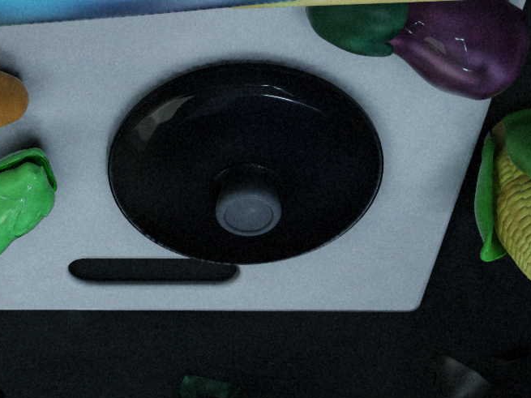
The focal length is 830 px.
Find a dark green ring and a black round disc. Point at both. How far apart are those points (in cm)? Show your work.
Dark green ring: pixel (230, 393), depth: about 51.6 cm
Black round disc: pixel (214, 143), depth: about 32.7 cm
Gap across the image: about 12.2 cm
Depth gap = 51.6 - 32.7 = 18.9 cm
Total distance = sqrt(gap across the image^2 + depth gap^2) = sqrt(12.2^2 + 18.9^2) = 22.5 cm
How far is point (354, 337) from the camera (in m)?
0.471
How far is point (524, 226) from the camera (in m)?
0.308
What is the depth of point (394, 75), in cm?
31.8
